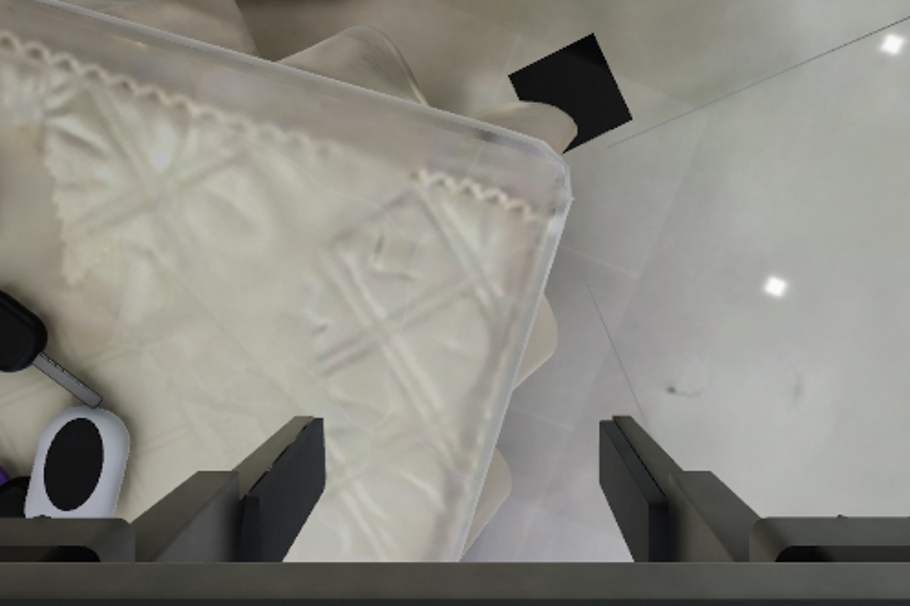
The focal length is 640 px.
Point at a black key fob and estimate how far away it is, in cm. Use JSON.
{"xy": [4, 327], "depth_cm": 24.9}
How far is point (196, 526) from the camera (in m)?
0.083
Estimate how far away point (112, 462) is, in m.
0.253
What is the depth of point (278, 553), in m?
0.108
